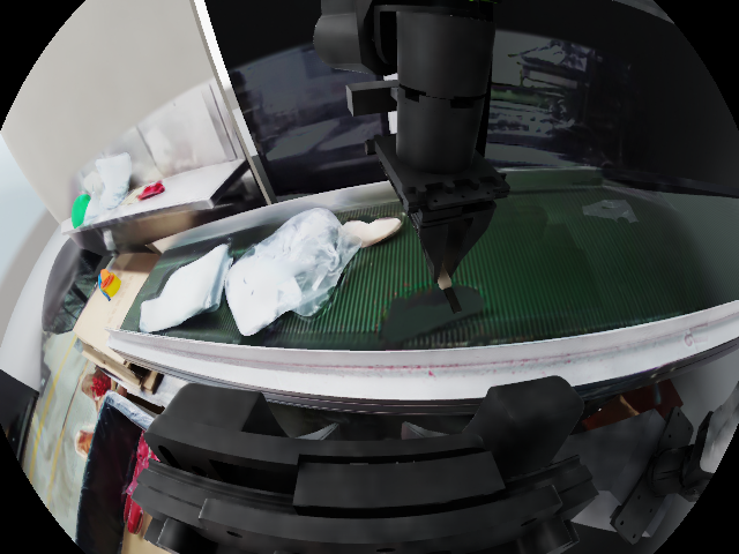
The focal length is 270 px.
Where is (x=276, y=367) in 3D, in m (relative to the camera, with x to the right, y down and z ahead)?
(-0.118, 0.116, 0.322)

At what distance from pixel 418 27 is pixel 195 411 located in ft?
0.561

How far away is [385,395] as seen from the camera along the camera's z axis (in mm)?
268

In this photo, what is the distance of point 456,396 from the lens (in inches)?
9.71

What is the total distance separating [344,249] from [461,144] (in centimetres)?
25.9

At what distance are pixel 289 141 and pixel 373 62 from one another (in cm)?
40.5

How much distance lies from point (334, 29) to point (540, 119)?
0.520 metres

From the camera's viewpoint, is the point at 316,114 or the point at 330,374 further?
the point at 316,114

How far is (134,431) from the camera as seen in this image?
44.8 cm

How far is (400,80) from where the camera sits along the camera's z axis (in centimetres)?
13.3

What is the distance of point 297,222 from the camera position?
17.85 inches

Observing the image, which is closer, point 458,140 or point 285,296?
point 458,140

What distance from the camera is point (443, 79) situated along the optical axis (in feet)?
0.377

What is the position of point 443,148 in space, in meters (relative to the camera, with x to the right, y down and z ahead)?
(0.046, -0.079, 0.152)

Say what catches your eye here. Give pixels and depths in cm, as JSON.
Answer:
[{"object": "metal conveyor rail", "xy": [475, 380], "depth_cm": 25.1}, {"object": "trimming knife", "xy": [445, 284], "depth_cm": 23.0}]

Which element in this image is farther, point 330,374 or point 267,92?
point 267,92

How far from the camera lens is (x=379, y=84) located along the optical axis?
202 mm

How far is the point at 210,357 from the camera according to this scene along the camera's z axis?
360mm
